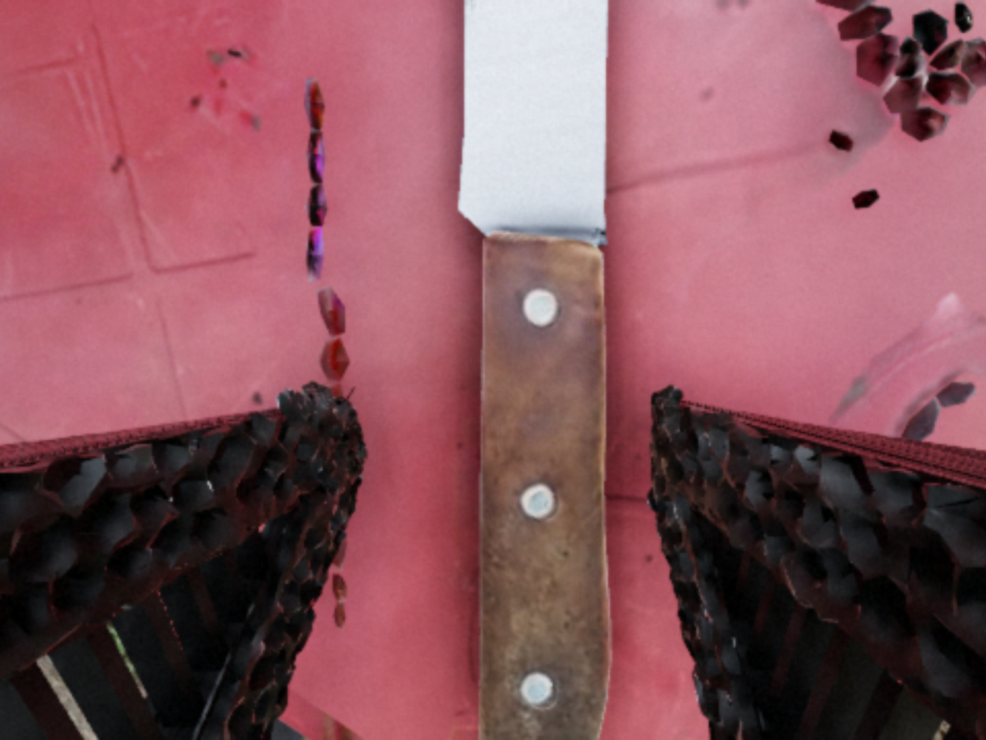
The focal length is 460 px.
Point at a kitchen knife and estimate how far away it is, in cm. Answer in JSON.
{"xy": [549, 416], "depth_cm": 8.7}
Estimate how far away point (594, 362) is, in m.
0.087
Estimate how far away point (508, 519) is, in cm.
8.8
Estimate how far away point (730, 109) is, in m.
0.095
